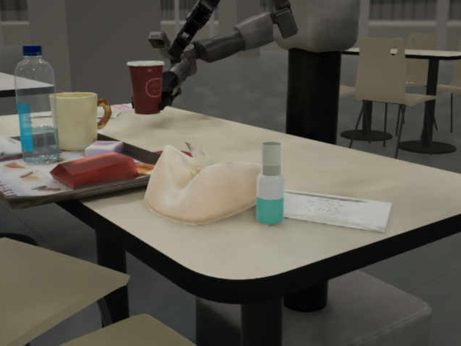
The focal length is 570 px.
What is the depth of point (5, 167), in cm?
98.5
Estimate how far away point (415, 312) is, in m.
1.509
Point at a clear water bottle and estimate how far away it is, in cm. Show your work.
Pixel: (30, 78)
Endpoints: (33, 56), (40, 164)
Apparent size = sqrt((40 - 33)^2 + (164 - 56)^2) = 108 px
Actual size ≈ 18.6 cm
Distance = focal length * actual size / apparent size = 570 * 18.6 / 108 = 98.2 cm
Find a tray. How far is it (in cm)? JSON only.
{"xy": [71, 194], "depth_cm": 78.2}
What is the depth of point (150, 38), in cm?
142.0
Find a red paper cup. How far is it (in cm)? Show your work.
Pixel: (144, 97)
Endpoints: (145, 66), (146, 114)
Apparent size = sqrt((146 - 145)^2 + (114 - 66)^2) = 48 px
Actual size ≈ 11.6 cm
Distance = focal length * actual size / apparent size = 570 * 11.6 / 48 = 137.8 cm
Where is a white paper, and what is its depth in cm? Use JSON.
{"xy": [323, 204], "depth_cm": 80.6}
